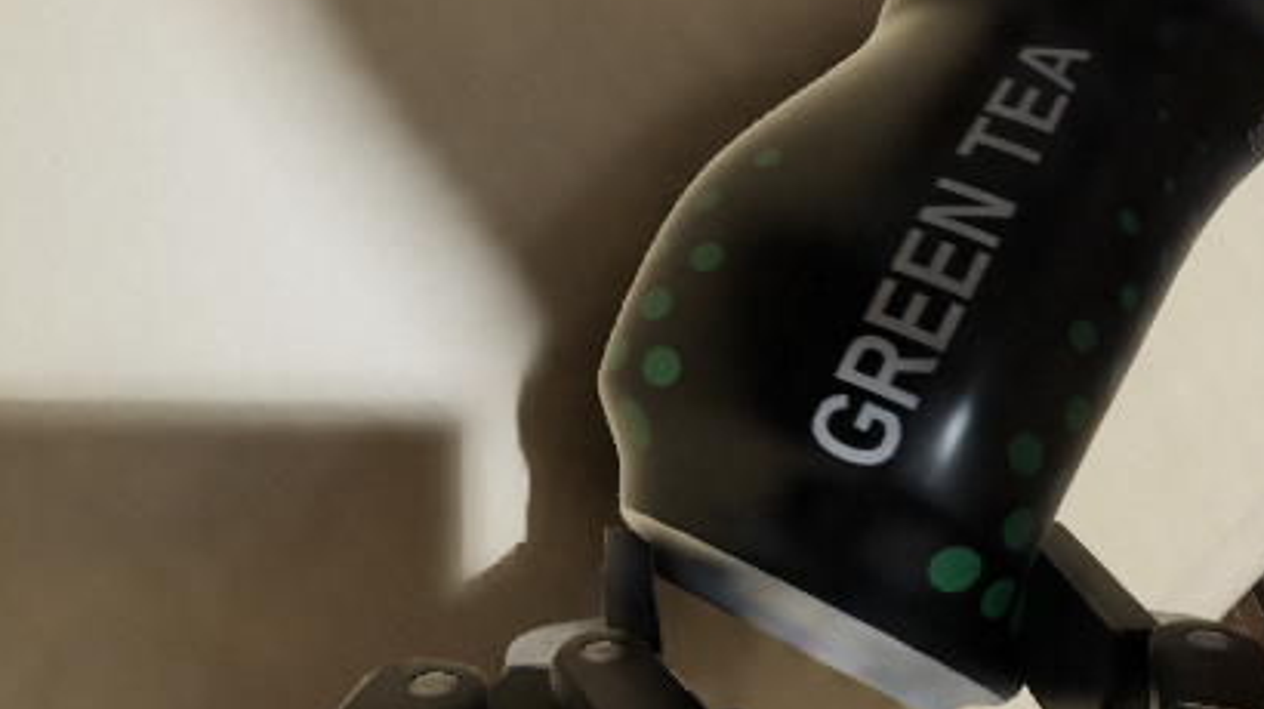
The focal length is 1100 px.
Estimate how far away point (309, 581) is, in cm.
17.3
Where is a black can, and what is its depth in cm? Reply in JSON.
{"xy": [914, 263], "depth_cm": 12.8}
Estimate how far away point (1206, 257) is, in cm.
23.3
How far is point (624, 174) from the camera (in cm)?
18.5
